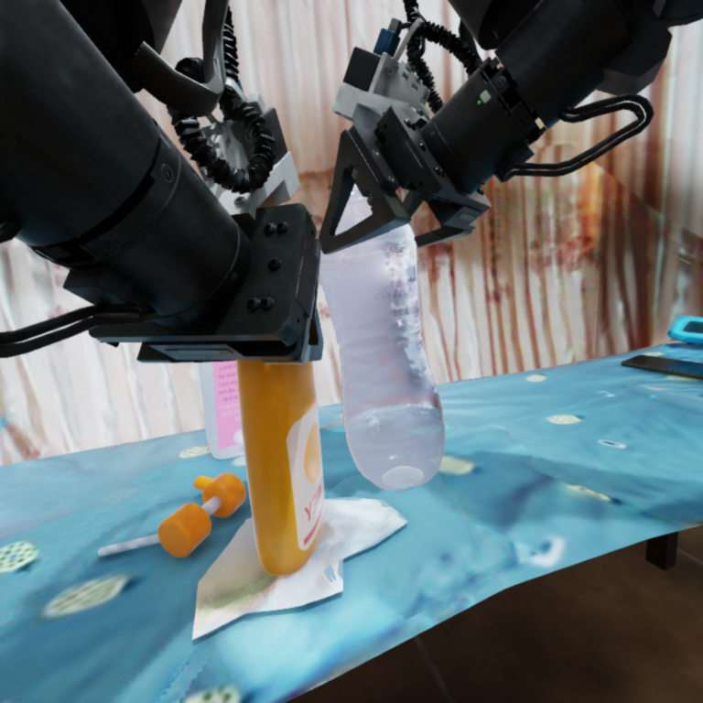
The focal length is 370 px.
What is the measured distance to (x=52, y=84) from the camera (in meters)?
0.08

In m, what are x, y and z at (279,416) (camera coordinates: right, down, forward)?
(-0.042, 0.038, 0.213)

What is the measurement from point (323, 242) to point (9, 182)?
206mm

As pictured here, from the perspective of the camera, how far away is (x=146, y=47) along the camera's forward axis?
0.11 meters

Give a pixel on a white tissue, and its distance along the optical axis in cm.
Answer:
[349,528], 27.3 cm

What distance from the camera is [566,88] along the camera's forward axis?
0.656ft

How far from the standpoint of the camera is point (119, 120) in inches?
3.83

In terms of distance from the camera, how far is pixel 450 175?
239 mm

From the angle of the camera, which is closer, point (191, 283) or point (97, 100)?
point (97, 100)

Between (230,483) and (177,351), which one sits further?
(230,483)

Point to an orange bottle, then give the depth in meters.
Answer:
(292,524), 0.225 meters

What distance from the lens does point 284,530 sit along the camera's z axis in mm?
223

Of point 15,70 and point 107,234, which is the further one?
point 107,234

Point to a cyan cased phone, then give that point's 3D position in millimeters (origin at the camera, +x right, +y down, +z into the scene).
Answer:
[693,329], at (660, -42, 705)

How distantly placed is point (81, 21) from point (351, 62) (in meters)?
0.22

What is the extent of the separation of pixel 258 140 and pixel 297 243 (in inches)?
2.19

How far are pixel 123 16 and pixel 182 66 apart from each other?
0.04 m

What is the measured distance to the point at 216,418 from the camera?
0.40m

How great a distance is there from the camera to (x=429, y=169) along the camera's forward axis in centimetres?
21.8

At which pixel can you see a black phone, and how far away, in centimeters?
[685,368], 59.9 centimeters

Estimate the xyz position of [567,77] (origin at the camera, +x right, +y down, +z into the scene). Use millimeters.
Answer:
(116, -147, 196)

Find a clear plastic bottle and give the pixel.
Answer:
(384,332)
